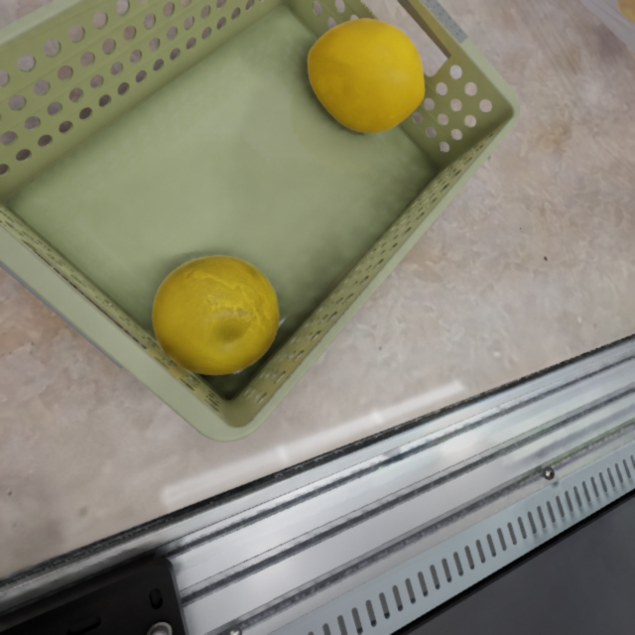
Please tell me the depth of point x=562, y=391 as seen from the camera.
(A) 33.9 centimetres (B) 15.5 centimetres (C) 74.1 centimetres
A

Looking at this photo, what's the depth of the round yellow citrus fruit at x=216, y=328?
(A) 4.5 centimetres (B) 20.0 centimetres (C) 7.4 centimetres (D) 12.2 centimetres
B

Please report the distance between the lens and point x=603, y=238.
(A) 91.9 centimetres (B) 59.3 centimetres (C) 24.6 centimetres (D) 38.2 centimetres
D

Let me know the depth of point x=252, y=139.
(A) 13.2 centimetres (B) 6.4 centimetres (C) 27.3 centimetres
C

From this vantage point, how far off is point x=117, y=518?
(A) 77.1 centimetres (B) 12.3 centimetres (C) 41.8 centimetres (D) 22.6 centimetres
D

